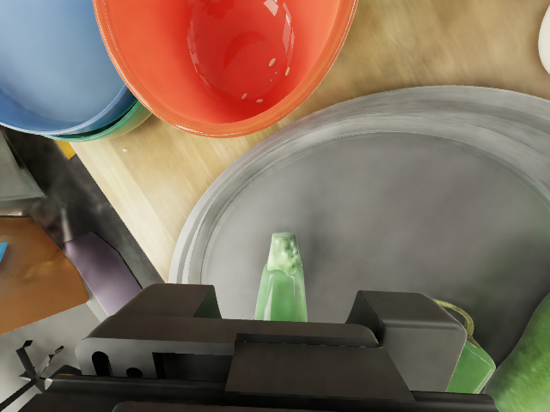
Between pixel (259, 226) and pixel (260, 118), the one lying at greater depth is pixel (259, 226).
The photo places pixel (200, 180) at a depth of 0.139m.
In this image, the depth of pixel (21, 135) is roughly 1.075m.
